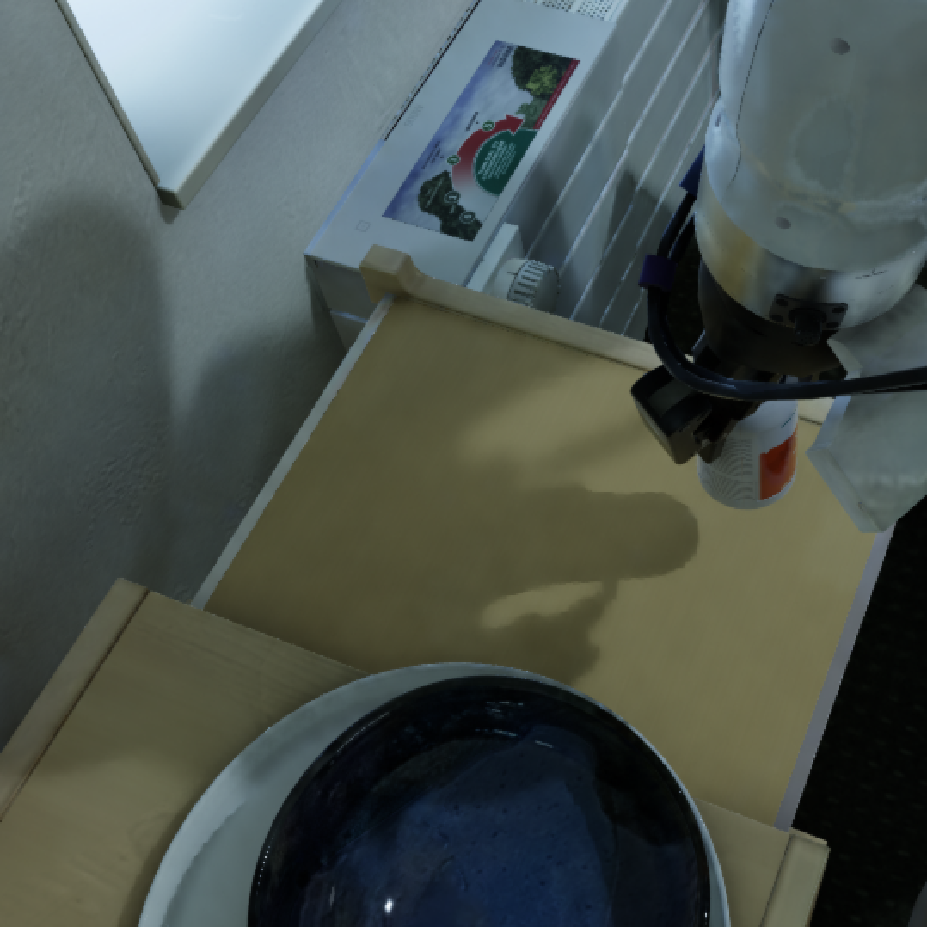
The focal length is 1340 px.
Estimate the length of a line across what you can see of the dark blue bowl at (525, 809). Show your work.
Real span ≈ 18.8 cm
Edges: (253, 881), (710, 881)
Span in pixels = 710 - 253 = 457 px
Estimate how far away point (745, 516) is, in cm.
75.8
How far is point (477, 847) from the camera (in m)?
0.610
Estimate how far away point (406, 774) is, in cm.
60.8
